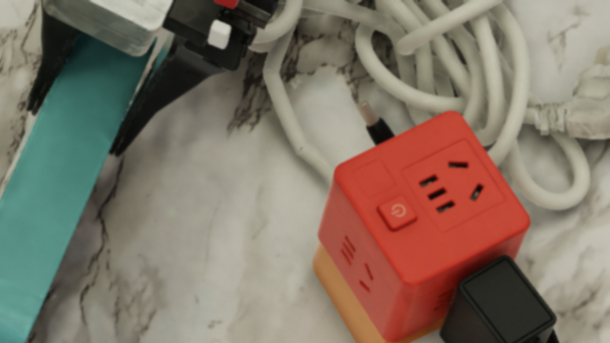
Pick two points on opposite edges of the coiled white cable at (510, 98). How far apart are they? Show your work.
Physical span ~ 11.5 cm
Edges: (356, 33), (604, 138)
Apparent span = sqrt((604 - 356)**2 + (138 - 33)**2) = 269 px
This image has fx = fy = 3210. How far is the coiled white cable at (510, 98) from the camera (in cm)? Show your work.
Depth = focal length * physical span / apparent span = 3210 * 11.5 / 269 = 137.2 cm
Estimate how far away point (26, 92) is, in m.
1.378
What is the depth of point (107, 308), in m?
1.339
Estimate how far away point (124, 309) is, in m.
1.339
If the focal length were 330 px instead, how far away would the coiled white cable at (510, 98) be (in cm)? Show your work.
Depth = focal length * physical span / apparent span = 330 * 11.5 / 269 = 14.1 cm
